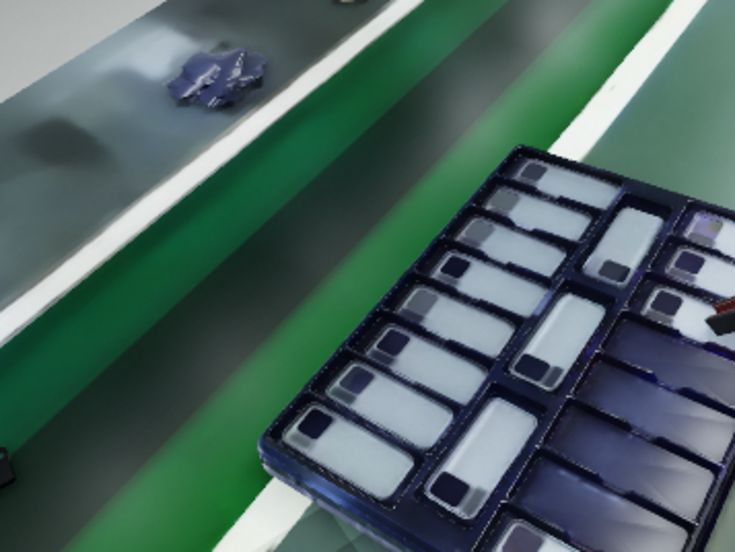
Q: What distance is the spot at pixel (651, 394) from the camera at?
A: 31.9 inches
Q: what is distance of the spot at pixel (554, 342) to the camera
A: 34.0 inches
Q: Distance of the spot at pixel (281, 62) from the lens?
A: 54.5 inches
